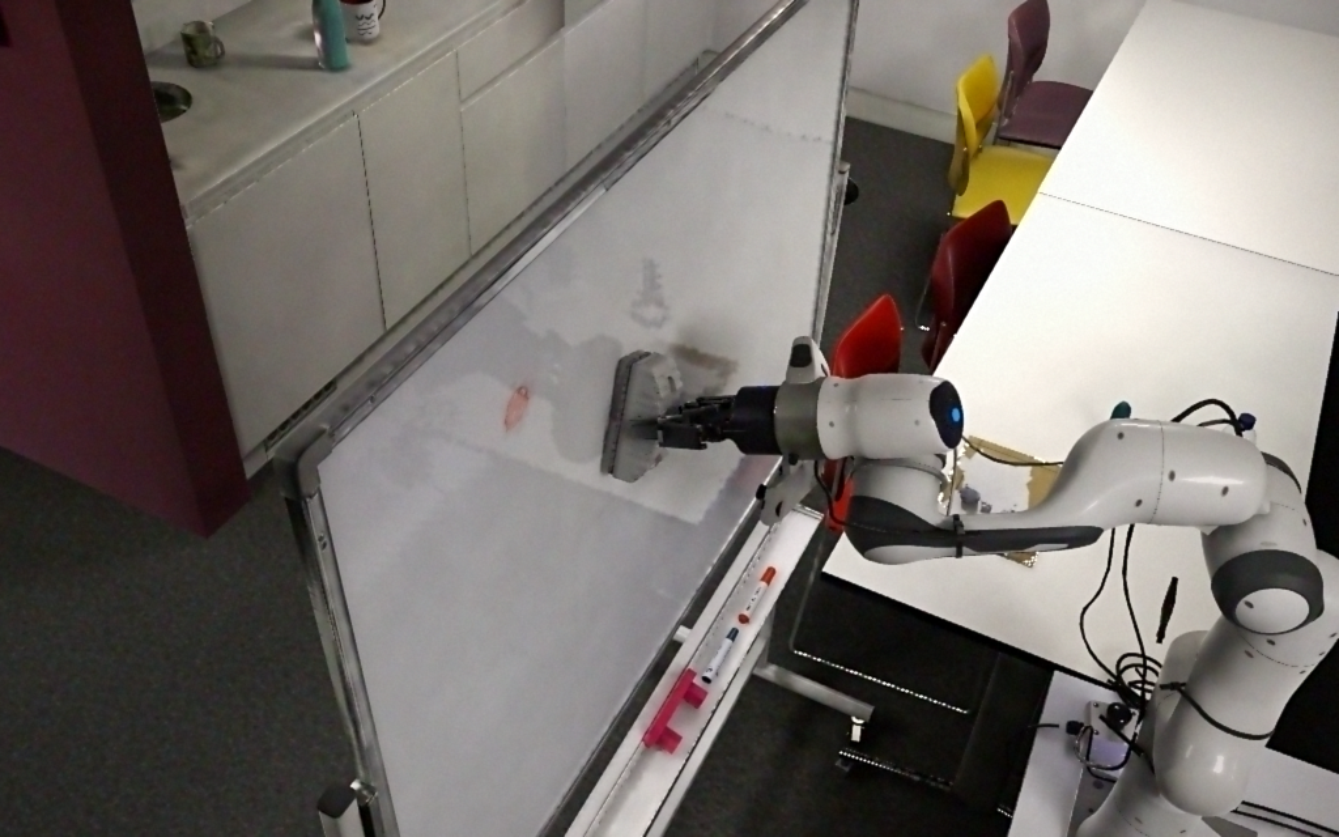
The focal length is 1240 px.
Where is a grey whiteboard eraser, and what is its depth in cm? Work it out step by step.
Pixel: (653, 391)
Endpoints: (636, 480), (659, 353)
Span in pixels = sqrt((659 - 636)**2 + (480 - 353)**2) = 129 px
Physical span ~ 14.5 cm
Distance = focal length * physical span / span in pixels = 1240 * 14.5 / 129 = 139.4 cm
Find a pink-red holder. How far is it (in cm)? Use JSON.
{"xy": [675, 697], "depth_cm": 199.5}
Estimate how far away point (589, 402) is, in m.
1.337
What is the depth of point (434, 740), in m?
1.250
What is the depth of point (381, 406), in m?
0.967
